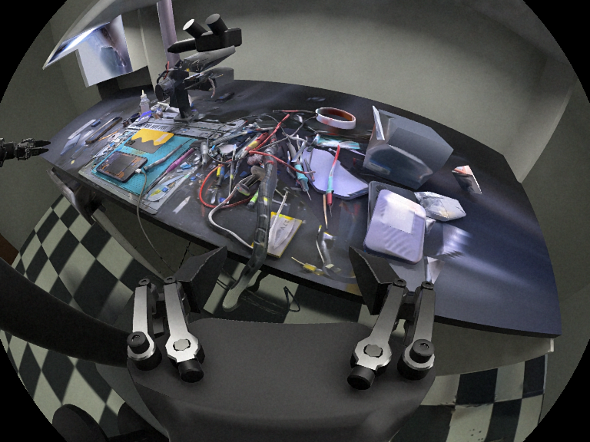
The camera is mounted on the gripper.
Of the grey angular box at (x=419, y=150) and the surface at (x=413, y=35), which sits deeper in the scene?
surface at (x=413, y=35)
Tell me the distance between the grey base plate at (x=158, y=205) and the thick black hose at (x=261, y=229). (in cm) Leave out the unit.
20.3
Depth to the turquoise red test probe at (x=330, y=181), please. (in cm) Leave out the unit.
33.6
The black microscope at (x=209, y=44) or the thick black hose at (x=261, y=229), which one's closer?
thick black hose
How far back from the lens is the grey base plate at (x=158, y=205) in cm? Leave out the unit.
31.2
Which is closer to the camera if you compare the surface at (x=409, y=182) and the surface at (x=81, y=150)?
surface at (x=409, y=182)
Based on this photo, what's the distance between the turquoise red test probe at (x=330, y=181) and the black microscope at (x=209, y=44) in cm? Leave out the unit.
35.5
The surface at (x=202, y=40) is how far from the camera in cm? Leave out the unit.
29.5
